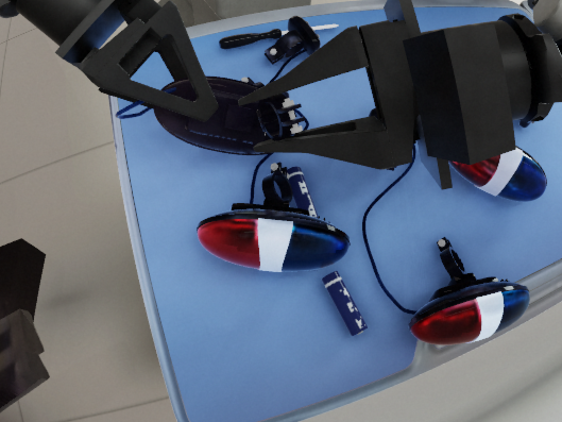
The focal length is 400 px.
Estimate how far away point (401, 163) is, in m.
0.185
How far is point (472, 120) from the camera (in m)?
0.105
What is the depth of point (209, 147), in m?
0.277
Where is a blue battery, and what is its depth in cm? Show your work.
Pixel: (353, 319)
Edge pixels: (329, 274), (360, 333)
Span in pixels = √((360 - 329)² + (333 - 274)²) = 67 px
True span ≈ 5.0 cm
Depth = focal length · true span / span in pixels = 400 · 5.0 / 67 = 29.9 cm
